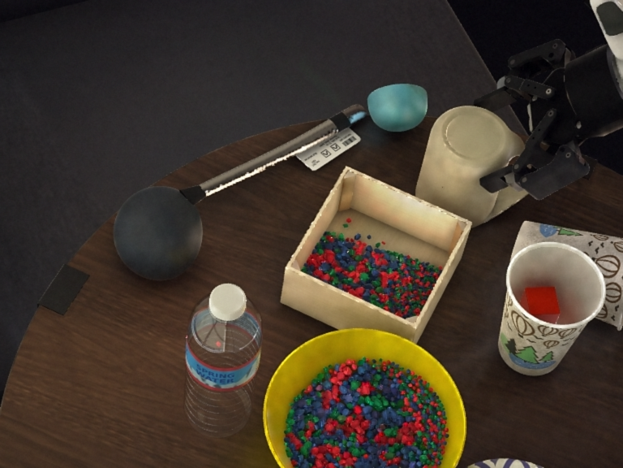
What's the camera's distance to the water bottle near [221, 348]?
1.30m
Find the distance between the gravel near [393, 262] and the camera.
1.55m
How far from the camera would you say pixel [112, 146] is?
2.39m
what is distance between the dark grey ladle near [144, 243] and the wooden box near [413, 230]
0.27m
From the camera's point of view, is the teal scoop near [392, 108] more than 3m away? (yes/no)
no
